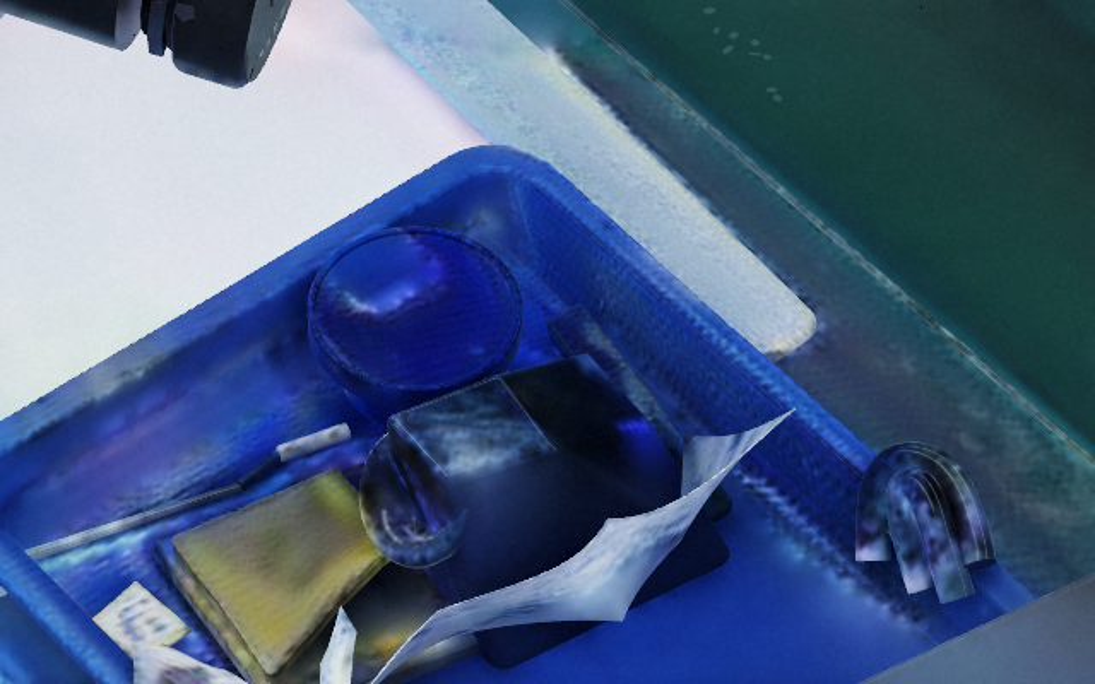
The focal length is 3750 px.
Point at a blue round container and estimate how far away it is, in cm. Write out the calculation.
Pixel: (385, 318)
Edges: (314, 356), (509, 270)
Apparent size = √((509 - 314)² + (356 - 270)²) = 213 px
Actual size ≈ 6.9 cm
Distance = focal length · actual size / apparent size = 3750 · 6.9 / 213 = 121.5 cm
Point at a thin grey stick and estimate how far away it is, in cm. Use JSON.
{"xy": [252, 477], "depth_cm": 117.1}
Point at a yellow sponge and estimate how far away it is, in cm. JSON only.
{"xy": [278, 589], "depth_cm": 113.0}
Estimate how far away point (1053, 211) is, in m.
1.263
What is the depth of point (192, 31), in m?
0.834
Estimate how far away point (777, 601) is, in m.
1.152
